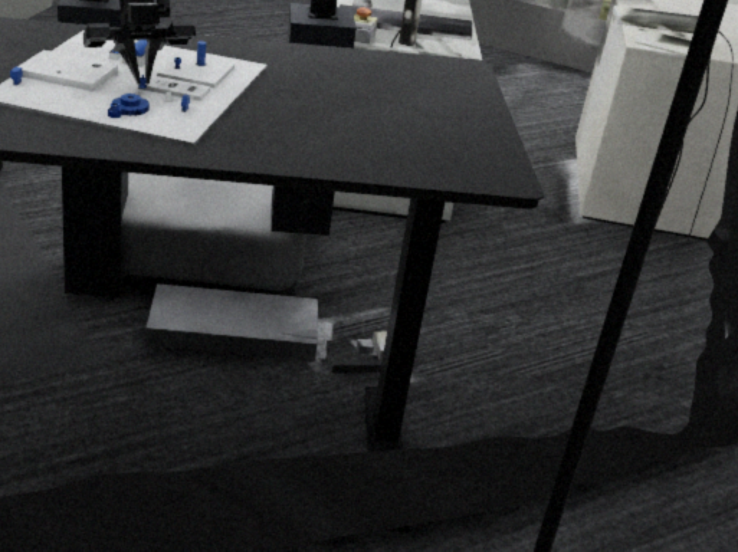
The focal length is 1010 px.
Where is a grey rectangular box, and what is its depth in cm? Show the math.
Pixel: (288, 322)
Endpoints: (149, 314), (317, 330)
Apparent size = sqrt((317 - 149)**2 + (330 - 314)**2) = 169 px
Physical size ~ 39.8 cm
Depth = focal length * physical size / apparent size = 1010 * 39.8 / 169 = 237.9 cm
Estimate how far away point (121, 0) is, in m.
1.72
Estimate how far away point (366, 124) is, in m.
1.72
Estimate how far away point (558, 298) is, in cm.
268.0
